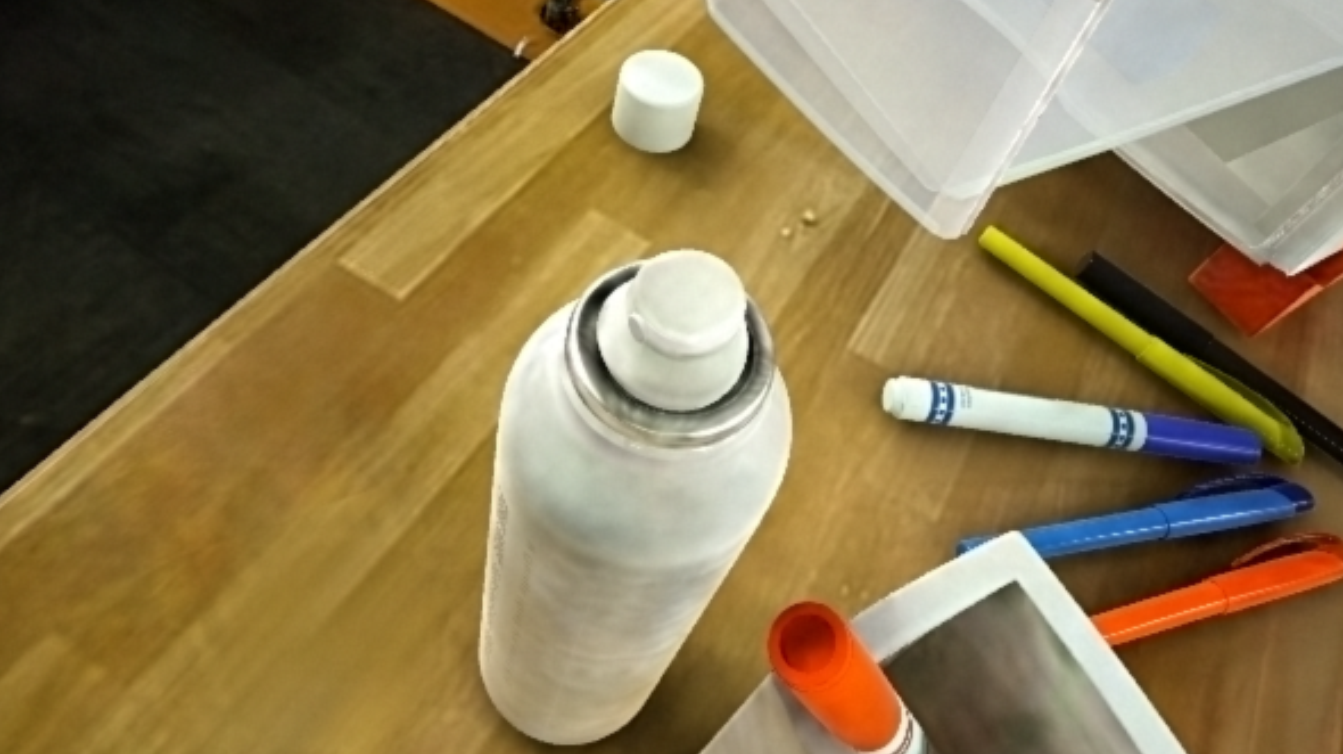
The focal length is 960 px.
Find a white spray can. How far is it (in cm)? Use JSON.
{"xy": [686, 456], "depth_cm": 13.8}
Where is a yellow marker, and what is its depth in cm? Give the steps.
Pixel: (1052, 283)
Edges: (984, 232), (1146, 348)
Apparent span = √((1146 - 984)² + (348 - 232)²) = 199 px
Physical span ≈ 7.4 cm
Depth = focal length × physical span / apparent span = 960 × 7.4 / 199 = 35.7 cm
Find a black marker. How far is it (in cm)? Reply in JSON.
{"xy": [1341, 445], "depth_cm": 35.3}
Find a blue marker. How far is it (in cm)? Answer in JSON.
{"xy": [1116, 534], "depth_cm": 31.1}
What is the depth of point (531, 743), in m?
0.251
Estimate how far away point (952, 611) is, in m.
0.194
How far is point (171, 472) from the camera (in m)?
0.276
